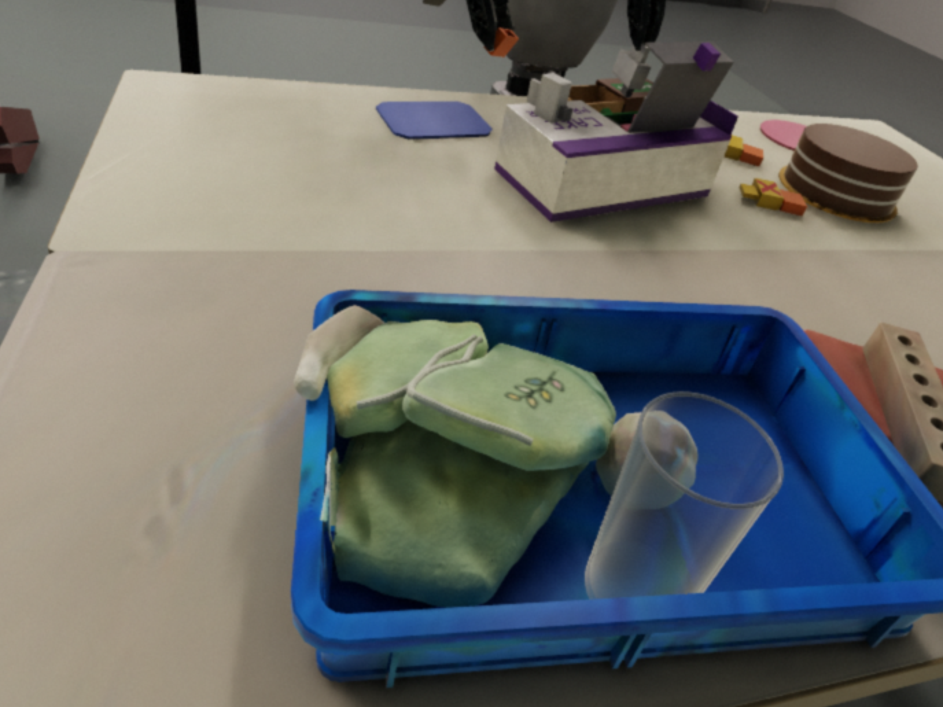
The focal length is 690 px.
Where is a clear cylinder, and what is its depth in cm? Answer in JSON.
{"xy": [725, 463], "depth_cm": 35.5}
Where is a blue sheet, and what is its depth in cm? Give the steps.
Pixel: (456, 124)
Edges: (384, 120), (485, 120)
Apparent size = 485 − 384 = 101 px
Actual size ≈ 13.6 cm
Distance = focal length × actual size ÷ apparent size = 690 × 13.6 ÷ 101 = 92.9 cm
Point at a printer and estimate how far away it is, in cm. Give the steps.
Pixel: (667, 142)
Edges: (498, 149), (730, 111)
Apparent size = √((730 − 498)² + (149 − 111)²) = 235 px
Actual size ≈ 27.5 cm
Distance = focal length × actual size ÷ apparent size = 690 × 27.5 ÷ 235 = 80.7 cm
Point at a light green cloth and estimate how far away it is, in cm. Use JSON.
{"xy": [452, 404], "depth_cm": 36.6}
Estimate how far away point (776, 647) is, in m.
0.379
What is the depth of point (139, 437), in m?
0.422
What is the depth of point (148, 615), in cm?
33.9
